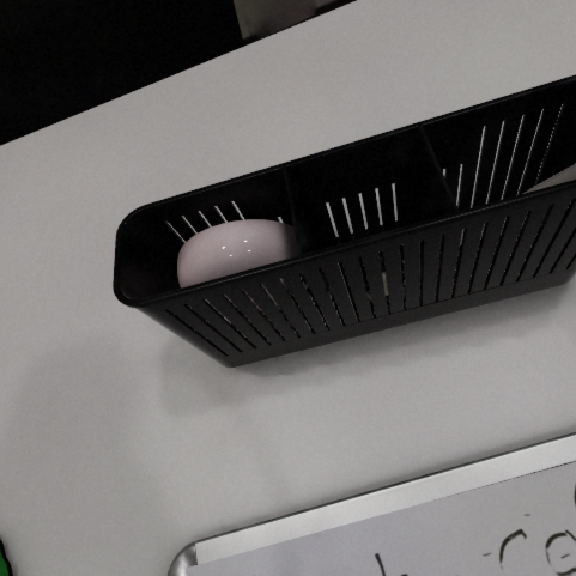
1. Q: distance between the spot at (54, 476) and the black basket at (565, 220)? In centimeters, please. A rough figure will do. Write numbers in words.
Thirty-five centimetres
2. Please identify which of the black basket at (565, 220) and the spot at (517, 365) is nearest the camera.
The black basket at (565, 220)
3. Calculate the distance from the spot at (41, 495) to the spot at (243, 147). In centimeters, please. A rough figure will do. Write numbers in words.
Thirty-three centimetres
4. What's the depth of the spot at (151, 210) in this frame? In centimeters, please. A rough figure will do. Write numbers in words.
Twenty-three centimetres
